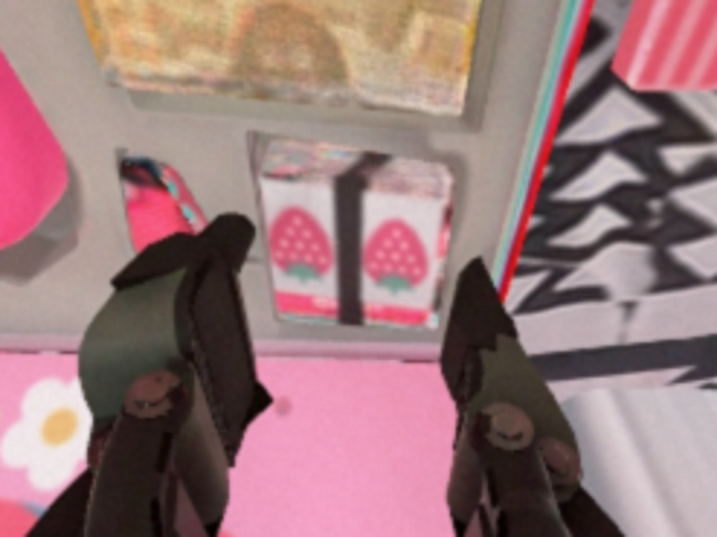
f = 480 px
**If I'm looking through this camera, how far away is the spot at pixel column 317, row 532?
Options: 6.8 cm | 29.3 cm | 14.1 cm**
14.1 cm

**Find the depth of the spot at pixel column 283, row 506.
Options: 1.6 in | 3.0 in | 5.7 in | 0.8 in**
5.7 in

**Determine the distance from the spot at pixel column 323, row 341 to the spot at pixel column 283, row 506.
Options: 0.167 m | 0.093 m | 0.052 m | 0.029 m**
0.052 m

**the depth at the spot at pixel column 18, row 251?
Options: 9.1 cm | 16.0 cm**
16.0 cm

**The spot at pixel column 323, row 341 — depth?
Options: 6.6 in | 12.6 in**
6.6 in

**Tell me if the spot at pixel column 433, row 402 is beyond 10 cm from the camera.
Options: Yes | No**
Yes

